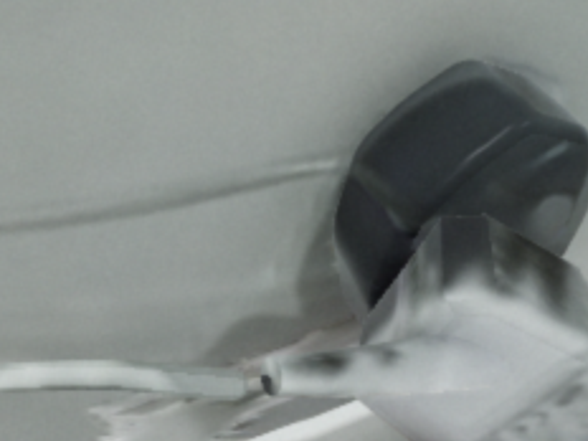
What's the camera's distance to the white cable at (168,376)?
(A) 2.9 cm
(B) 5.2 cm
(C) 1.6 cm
B

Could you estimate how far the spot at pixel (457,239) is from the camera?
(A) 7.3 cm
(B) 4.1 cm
A

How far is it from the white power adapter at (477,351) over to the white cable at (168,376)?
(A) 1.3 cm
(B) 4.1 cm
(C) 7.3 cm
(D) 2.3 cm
B

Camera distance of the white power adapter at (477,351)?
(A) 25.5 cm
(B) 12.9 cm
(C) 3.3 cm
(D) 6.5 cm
D

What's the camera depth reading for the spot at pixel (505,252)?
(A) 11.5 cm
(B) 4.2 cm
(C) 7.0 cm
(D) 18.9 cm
C

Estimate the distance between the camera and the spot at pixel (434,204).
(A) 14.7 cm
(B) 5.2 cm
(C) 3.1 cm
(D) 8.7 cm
D

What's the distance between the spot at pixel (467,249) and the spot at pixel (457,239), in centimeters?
0.3 cm

